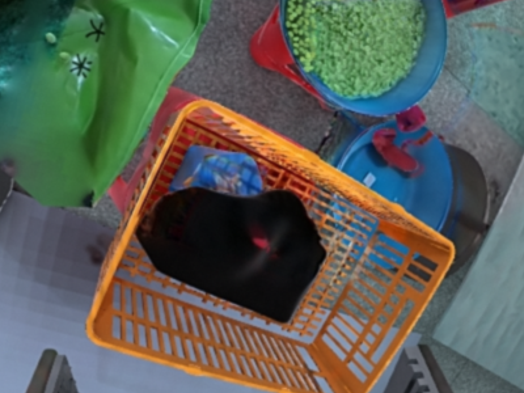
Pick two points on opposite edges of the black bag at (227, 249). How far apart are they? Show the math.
True size ≈ 16.4 cm
Edge pixels: (210, 294), (250, 195)
Apparent size = sqrt((250 - 210)^2 + (294 - 195)^2) = 107 px
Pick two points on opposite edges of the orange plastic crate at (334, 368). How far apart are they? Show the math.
True size ≈ 33.5 cm
Edge pixels: (215, 378), (323, 162)
Apparent size = sqrt((323 - 215)^2 + (378 - 162)^2) = 241 px
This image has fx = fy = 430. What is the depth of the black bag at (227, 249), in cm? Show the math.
Distance = focal length * true size / apparent size = 430 * 16.4 / 107 = 65.9 cm
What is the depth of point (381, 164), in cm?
126.3
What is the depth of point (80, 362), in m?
1.26
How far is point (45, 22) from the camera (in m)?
0.47
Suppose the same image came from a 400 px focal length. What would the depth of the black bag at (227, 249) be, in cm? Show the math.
Distance = focal length * true size / apparent size = 400 * 16.4 / 107 = 61.3 cm
